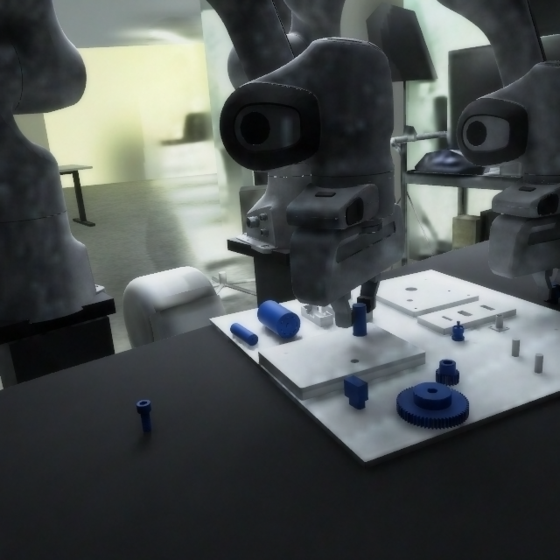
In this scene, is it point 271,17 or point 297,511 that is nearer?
point 297,511

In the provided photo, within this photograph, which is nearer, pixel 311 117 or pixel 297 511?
pixel 297 511

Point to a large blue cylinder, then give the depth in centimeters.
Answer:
(267, 311), 70.7 centimeters

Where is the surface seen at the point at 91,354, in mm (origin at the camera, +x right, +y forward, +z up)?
(-278, 833, -110)

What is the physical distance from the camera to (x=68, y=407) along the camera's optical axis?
1.885 feet

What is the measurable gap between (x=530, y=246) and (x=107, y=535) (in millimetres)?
569

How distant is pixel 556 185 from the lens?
2.215 feet

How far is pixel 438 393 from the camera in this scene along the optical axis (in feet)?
1.629

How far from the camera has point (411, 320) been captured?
0.719m

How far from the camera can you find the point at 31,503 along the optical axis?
431 mm

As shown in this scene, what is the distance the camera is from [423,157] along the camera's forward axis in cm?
215.7

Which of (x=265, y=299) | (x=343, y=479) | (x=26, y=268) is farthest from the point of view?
(x=265, y=299)

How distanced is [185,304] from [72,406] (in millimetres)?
349

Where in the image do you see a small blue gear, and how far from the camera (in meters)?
(446,371), 0.548 meters

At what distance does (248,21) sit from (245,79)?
0.306 metres

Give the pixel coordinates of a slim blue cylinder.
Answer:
(253,339)

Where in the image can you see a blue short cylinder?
[362, 323]

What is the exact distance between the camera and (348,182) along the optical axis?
562mm

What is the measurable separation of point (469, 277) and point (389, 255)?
288 millimetres

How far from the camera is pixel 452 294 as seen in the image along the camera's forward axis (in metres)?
0.780

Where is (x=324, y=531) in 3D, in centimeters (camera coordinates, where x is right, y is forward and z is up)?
(3.0, 38.2, -17.0)
